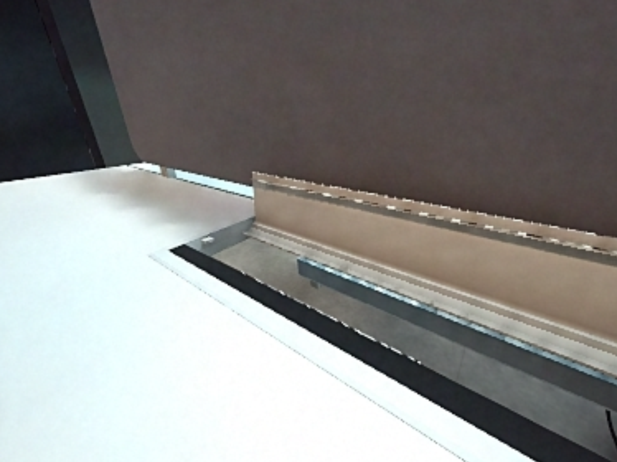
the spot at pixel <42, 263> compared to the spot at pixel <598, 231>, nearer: the spot at pixel <598, 231>
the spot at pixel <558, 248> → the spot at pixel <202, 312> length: 0.219m
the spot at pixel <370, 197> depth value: 0.206m
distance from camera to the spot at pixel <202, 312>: 0.175m
